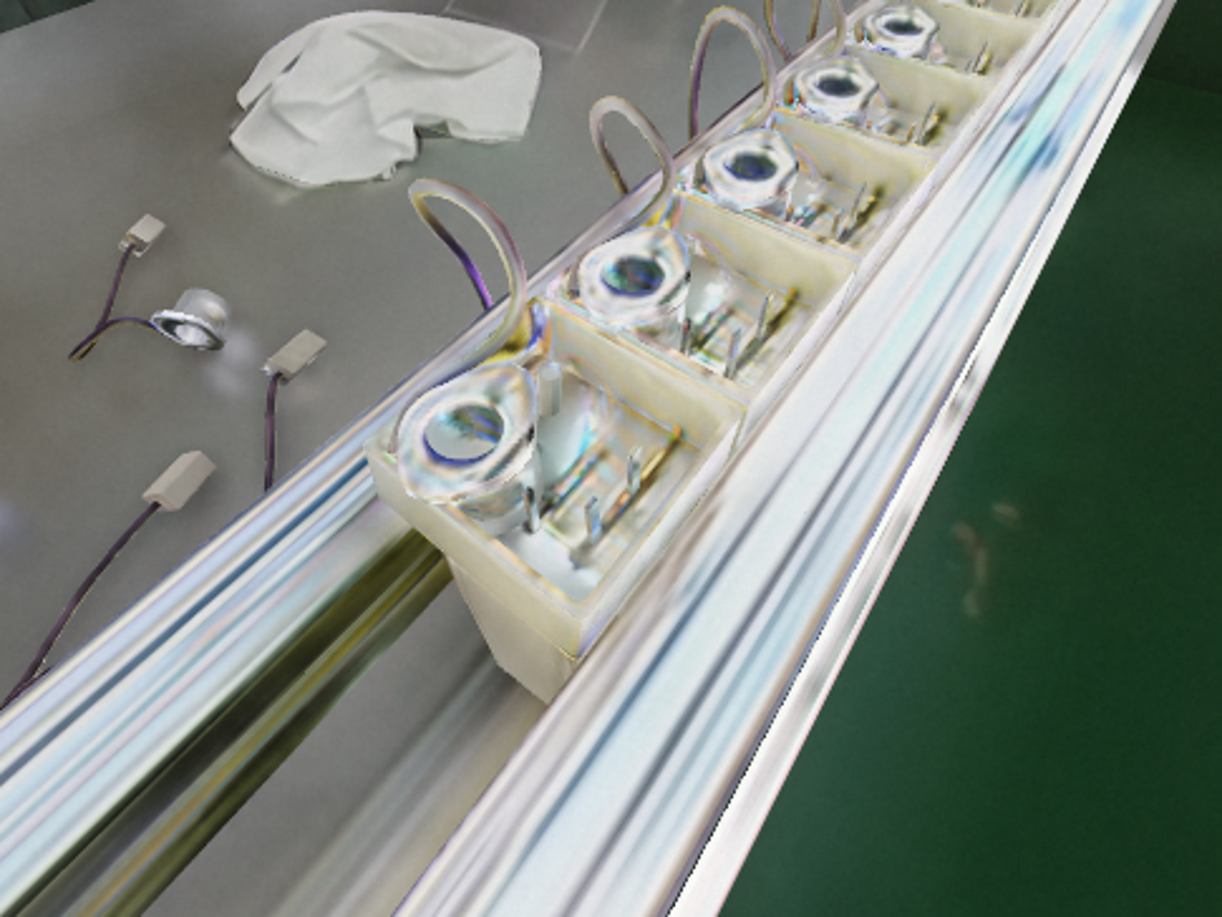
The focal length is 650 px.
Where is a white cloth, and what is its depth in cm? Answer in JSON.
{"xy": [437, 76], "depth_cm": 46.2}
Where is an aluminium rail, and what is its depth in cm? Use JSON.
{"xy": [603, 772], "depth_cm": 10.0}
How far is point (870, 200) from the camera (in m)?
0.184
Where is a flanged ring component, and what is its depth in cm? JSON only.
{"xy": [490, 459], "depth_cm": 10.8}
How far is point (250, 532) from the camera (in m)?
0.127
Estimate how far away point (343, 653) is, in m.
0.131
